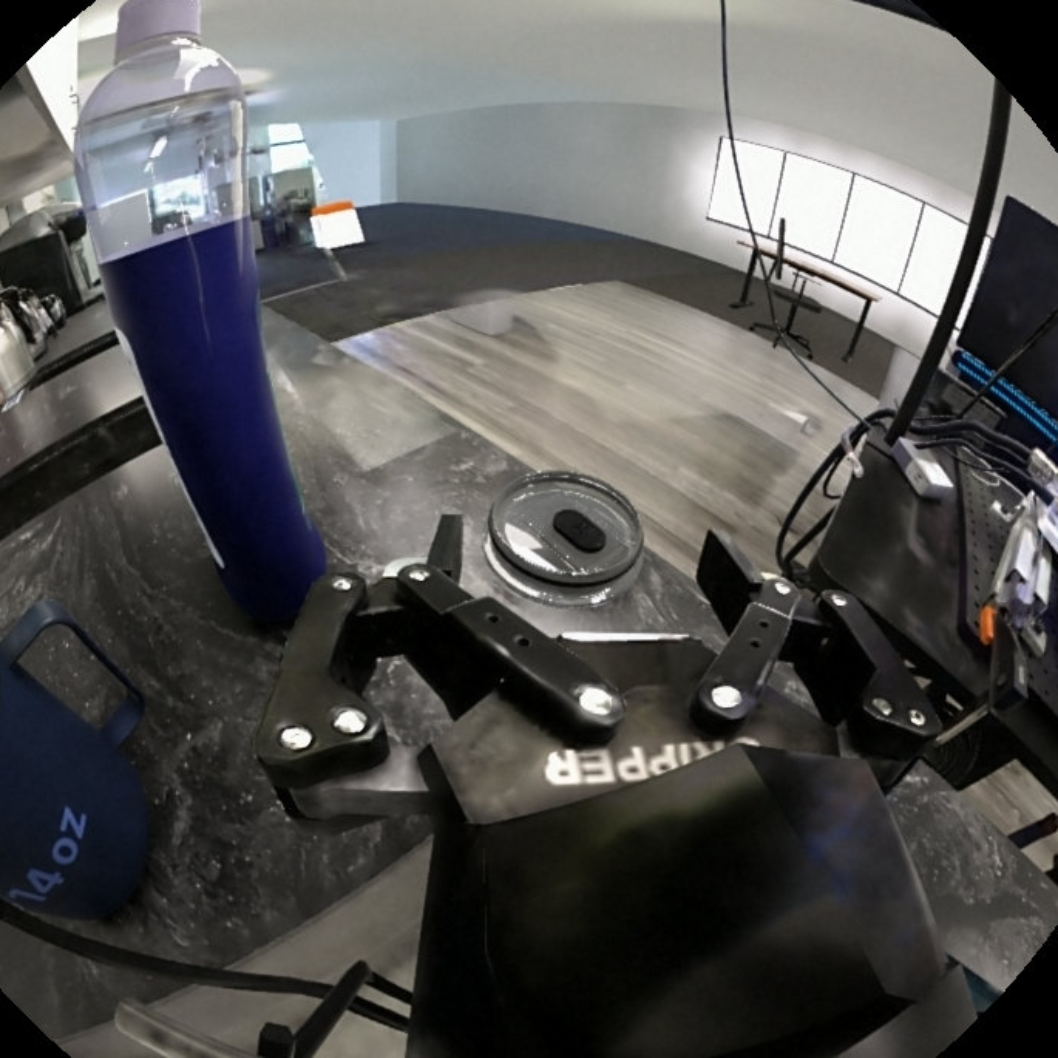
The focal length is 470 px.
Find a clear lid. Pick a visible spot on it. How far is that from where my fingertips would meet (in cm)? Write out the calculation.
Where the fingertips would meet: at (582, 529), depth ≈ 17.2 cm
Clear lid: at (590, 544), depth ≈ 22.8 cm
Forward = object depth - fingertip depth = 22.8 - 17.2 = 5.6 cm
Right of the fingertips ≈ 1.4 cm
Down from the fingertips ≈ 0.6 cm
Distance = √(forward² + right² + down²) = √(5.6² + 1.4² + 0.6²) = 5.8 cm
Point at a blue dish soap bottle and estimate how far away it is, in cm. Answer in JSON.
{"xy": [178, 340], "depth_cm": 10.2}
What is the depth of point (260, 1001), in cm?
13.1
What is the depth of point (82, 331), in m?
0.622
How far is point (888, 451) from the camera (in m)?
0.390
